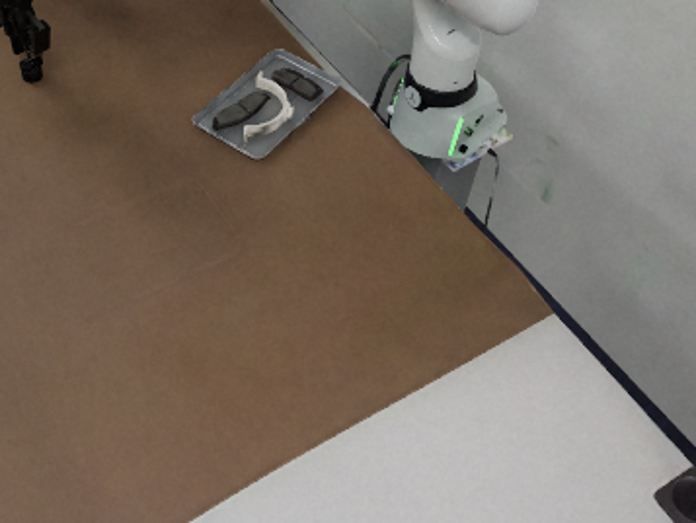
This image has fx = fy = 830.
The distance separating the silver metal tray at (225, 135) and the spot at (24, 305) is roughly 0.4 m.
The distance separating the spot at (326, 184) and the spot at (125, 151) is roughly 0.3 m.
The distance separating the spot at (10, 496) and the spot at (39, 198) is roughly 0.4 m.
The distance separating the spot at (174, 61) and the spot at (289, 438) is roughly 0.7 m.
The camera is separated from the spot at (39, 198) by 1.2 m.
